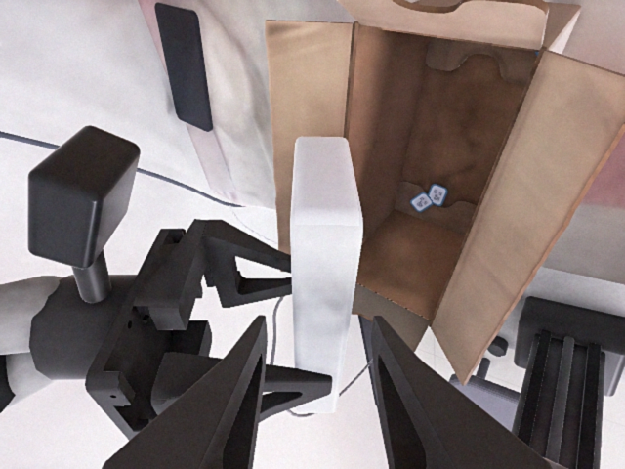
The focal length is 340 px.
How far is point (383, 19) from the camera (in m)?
0.179
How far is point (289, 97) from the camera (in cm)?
22.7
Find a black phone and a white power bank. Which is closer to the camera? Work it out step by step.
Black phone: at (194, 108), depth ≈ 53.1 cm
White power bank: at (315, 246), depth ≈ 11.2 cm
Comparison: 11.2 < 53.1
Closer to the camera: white power bank
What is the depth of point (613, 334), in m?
0.582
